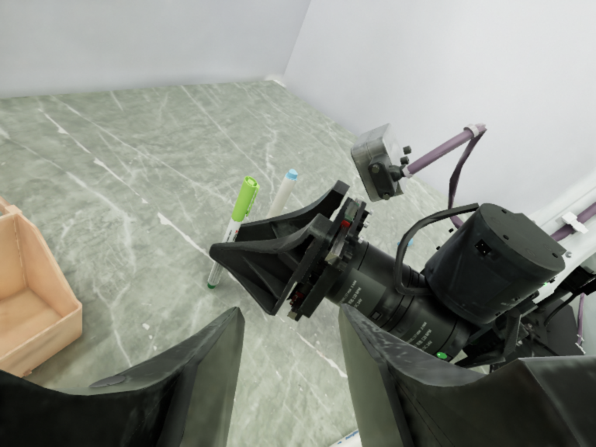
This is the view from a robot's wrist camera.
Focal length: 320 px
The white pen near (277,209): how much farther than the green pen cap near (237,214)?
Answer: Something like 82 millimeters.
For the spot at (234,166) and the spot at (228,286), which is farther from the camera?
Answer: The spot at (234,166), I'd say.
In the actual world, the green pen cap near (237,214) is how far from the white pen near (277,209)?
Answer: Roughly 88 millimeters in a straight line.
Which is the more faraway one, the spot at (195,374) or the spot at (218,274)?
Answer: The spot at (218,274), I'd say.
